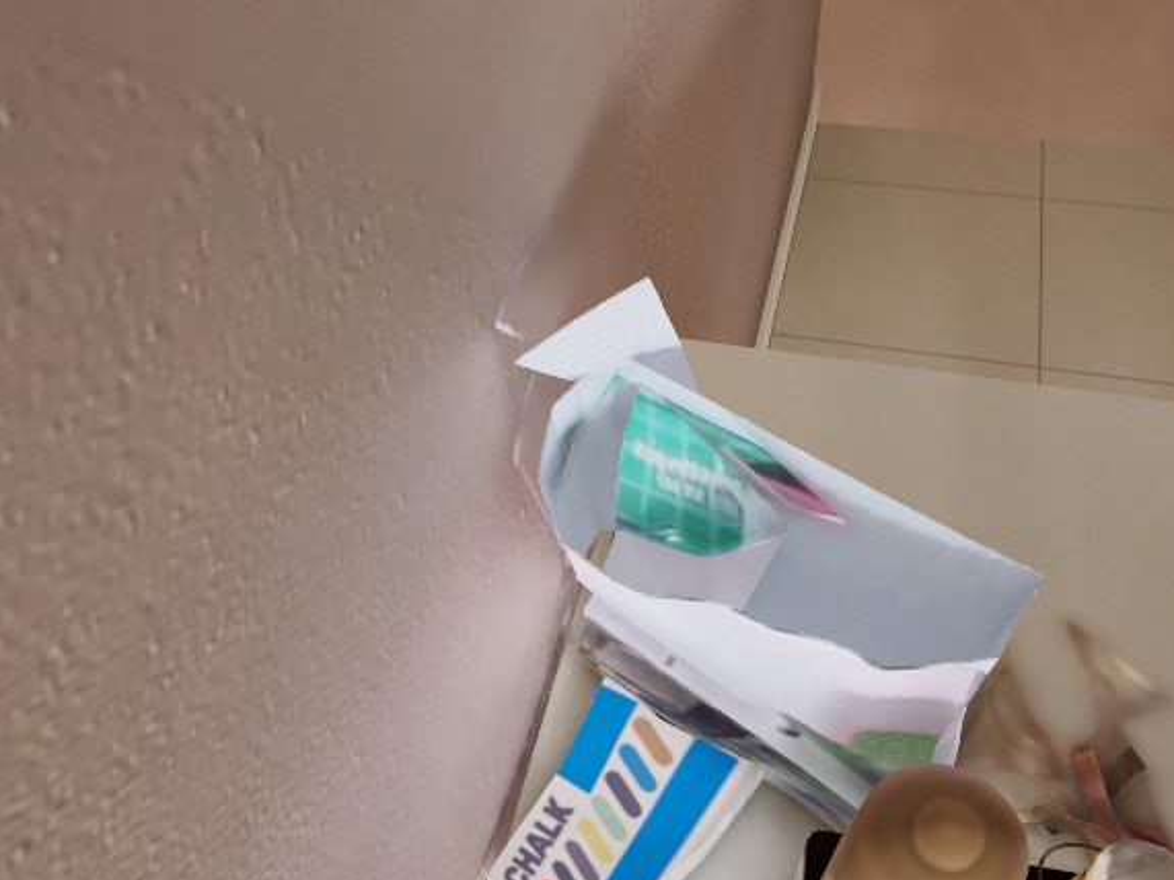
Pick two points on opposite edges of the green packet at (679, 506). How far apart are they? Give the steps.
Real span ≈ 5.6 cm
Endpoints: (635, 551), (725, 461)
Apparent span = √((725 - 635)² + (551 - 461)²) = 127 px
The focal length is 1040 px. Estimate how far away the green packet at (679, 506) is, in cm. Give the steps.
Depth = focal length · real span / apparent span = 1040 · 5.6 / 127 = 45.9 cm
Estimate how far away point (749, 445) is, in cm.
45.8
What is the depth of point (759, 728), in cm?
55.6
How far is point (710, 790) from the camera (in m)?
0.559
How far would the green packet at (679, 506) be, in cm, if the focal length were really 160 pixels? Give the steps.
Depth = focal length · real span / apparent span = 160 · 5.6 / 127 = 7.1 cm
